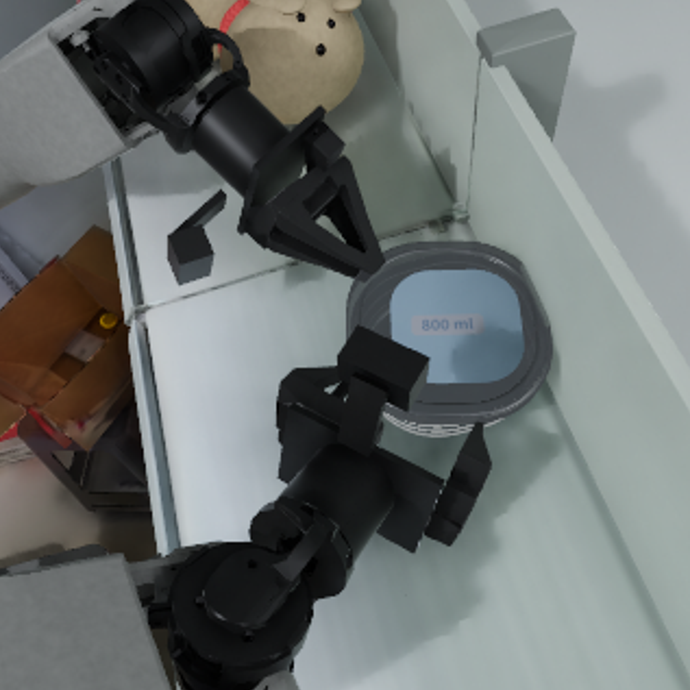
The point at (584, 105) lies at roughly 26 in from the camera.
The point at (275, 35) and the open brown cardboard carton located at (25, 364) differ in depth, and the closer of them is the point at (275, 35).
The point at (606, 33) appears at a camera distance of 28 in.
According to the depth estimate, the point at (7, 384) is 60 in from the camera.
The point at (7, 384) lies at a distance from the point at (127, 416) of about 11 in.
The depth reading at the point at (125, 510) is 75 in.
